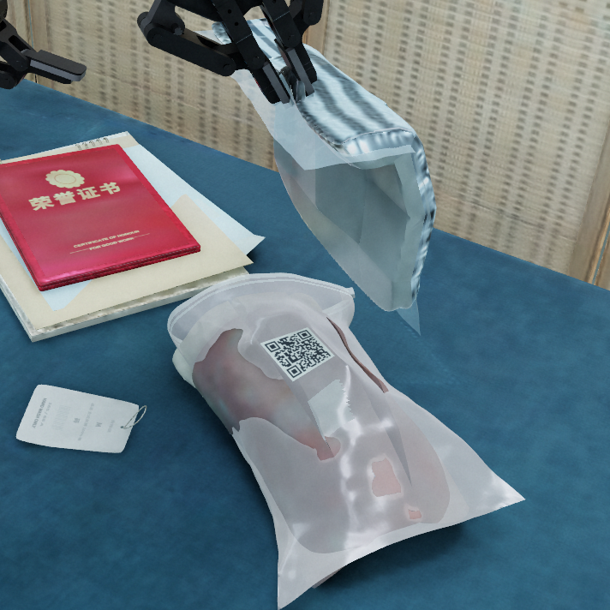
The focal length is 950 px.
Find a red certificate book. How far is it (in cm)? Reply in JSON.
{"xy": [56, 233], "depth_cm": 92.4}
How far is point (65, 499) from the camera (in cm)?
69.8
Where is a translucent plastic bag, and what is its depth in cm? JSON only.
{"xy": [317, 510], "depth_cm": 66.8}
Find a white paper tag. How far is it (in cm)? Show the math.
Location: (92, 414)
Opposite edges: (25, 411), (130, 433)
Size in pixels = √((130 - 25)² + (433 - 411)²) = 107 px
Physical size ≈ 8.2 cm
Distance = focal length · physical size / size in pixels = 950 · 8.2 / 107 = 72.8 cm
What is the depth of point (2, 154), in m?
1.066
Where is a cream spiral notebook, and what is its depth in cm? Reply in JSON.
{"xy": [110, 292], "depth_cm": 87.6}
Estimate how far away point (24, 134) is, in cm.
110.8
